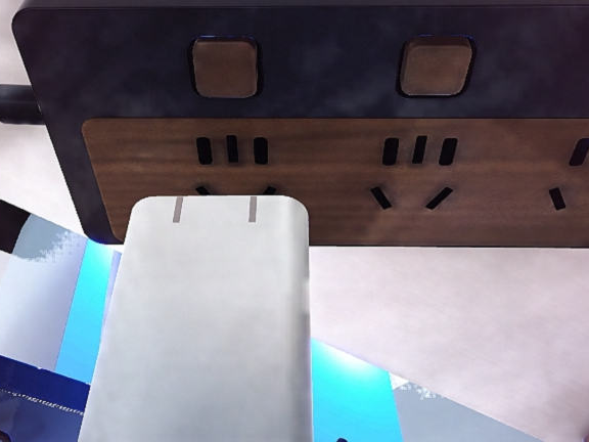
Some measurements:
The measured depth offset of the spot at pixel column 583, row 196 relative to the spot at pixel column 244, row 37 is 1.2 inches.
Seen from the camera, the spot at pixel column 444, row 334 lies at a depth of 10.2 inches.
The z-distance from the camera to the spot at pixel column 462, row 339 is 10.3 inches.
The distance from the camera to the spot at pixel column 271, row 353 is 3.5 inches.
